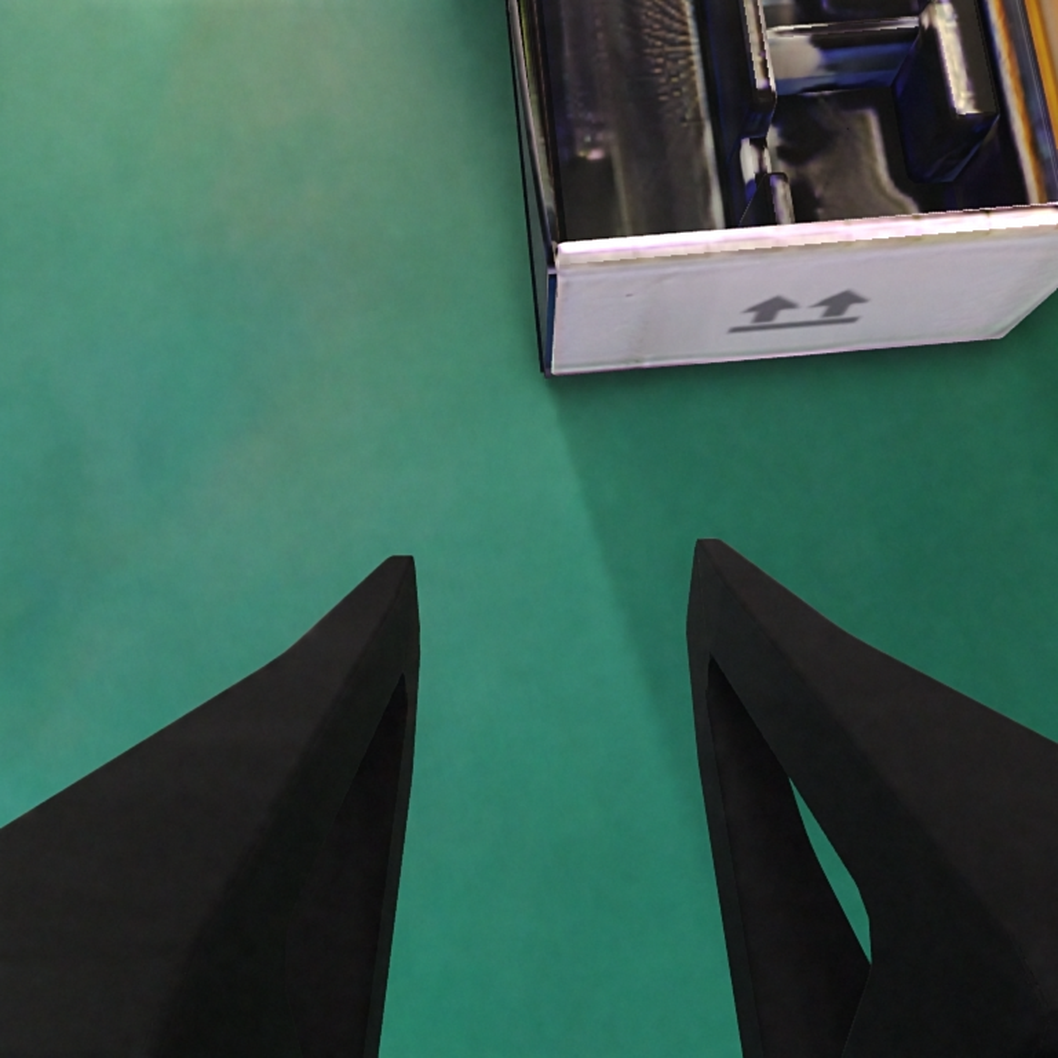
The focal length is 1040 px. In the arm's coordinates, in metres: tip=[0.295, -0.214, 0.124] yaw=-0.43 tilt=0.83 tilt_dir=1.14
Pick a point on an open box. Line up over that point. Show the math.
Open box: pixel (962, 255)
Going straight down, the gripper lands at: (542, 670)
Offset right in the image ≈ 0.084 m
Offset up in the image ≈ 0.078 m
Image right, in the arm's axes = (cos(yaw), sin(yaw)) = (cos(-0.43), sin(-0.43)) = (0.909, -0.417)
Image up, in the arm's axes = (-sin(yaw), cos(yaw)) = (0.417, 0.909)
Move = offset right × image right + offset up × image up = 0.084 × (0.909, -0.417) + 0.078 × (0.417, 0.909) = (0.109, 0.036) m
Target = tip + move = (0.295, -0.214) + (0.109, 0.036) = (0.404, -0.178) m
Distance to move = √(0.109² + 0.036²) = 0.115 m
Lined up to begin with (within 0.02 m)? 0.115 ≥ 0.02, so no
